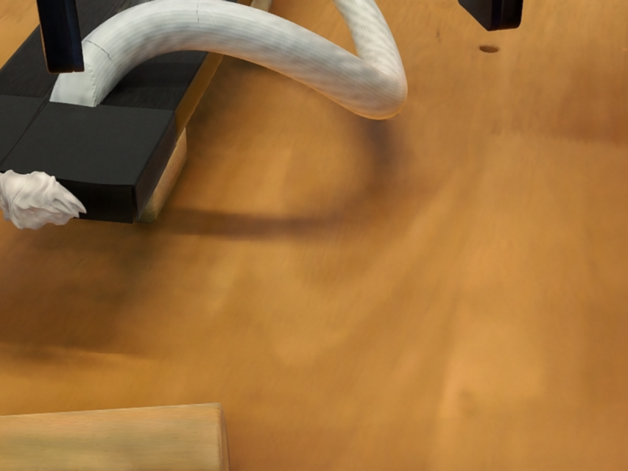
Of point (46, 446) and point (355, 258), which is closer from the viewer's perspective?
point (46, 446)

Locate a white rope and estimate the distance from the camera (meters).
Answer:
[142,32], 0.439 meters

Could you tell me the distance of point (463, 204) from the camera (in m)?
0.494

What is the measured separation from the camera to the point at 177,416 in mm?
335

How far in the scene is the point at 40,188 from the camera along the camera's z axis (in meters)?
0.384

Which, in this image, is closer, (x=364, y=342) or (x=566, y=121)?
(x=364, y=342)

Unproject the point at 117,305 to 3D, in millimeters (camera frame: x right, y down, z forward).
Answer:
(-64, 23, 432)

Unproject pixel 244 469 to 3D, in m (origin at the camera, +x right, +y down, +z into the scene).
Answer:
(-0.019, 0.065, 0.366)

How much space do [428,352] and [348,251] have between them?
63mm

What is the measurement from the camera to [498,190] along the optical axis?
1.652 ft

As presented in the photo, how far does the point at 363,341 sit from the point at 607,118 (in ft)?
0.648

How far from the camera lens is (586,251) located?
468 millimetres

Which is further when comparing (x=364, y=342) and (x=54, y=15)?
(x=364, y=342)

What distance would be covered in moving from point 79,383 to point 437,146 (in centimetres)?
19.9

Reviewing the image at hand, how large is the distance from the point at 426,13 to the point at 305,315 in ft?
0.885

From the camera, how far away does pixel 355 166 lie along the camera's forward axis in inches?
20.36

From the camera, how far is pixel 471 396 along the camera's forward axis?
1.298ft

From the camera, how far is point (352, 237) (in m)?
0.472
